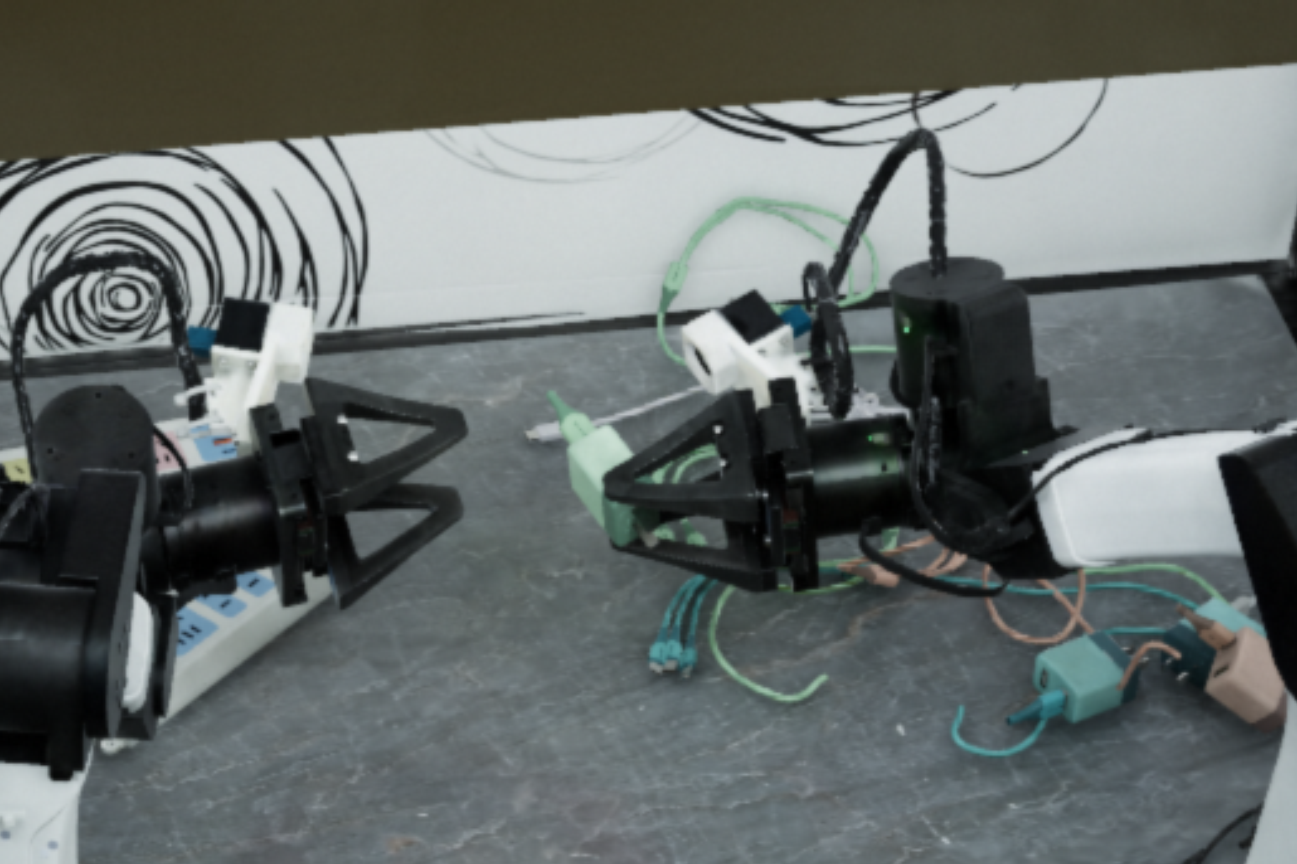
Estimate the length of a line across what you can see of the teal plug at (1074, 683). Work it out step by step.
Physical size ~ 4.4 cm
Edge pixels: (1060, 645), (1087, 717)
Size in the image = sqrt((1087 - 1060)**2 + (717 - 645)**2) = 77 px
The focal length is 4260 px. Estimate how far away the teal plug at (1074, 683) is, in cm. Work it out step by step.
Depth = focal length * physical size / size in the image = 4260 * 4.4 / 77 = 243.4 cm
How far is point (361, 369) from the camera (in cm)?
259.1
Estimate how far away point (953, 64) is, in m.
1.291
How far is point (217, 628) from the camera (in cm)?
235.4
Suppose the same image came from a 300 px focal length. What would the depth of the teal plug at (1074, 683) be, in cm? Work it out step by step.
Depth = focal length * physical size / size in the image = 300 * 4.4 / 77 = 17.1 cm
